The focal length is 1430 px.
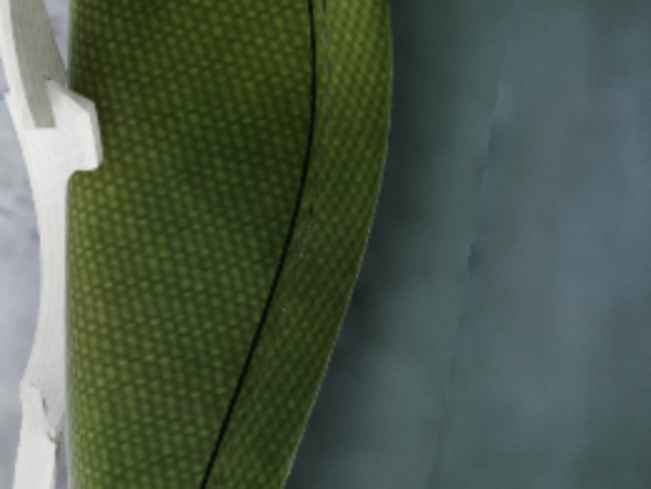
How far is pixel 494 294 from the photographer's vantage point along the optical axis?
5.71 inches

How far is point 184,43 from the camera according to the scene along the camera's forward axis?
0.124 m

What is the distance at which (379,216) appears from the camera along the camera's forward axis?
145 mm

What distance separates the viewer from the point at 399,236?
145 mm

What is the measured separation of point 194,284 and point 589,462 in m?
0.047

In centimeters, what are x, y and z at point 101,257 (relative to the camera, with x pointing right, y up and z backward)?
(-2.0, -0.1, -12.6)

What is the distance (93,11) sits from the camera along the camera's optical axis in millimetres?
126

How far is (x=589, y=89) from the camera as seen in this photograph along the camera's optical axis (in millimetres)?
143

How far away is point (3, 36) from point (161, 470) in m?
0.039

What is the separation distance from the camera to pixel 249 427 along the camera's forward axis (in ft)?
0.407

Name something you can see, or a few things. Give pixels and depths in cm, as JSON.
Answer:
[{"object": "lace", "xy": [33, 73], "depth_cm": 11.9}]

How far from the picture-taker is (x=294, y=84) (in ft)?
0.405

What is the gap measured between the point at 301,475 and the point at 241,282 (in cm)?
3.0

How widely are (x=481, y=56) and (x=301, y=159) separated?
2.8 cm

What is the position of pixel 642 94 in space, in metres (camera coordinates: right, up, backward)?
(0.032, 0.015, -0.143)
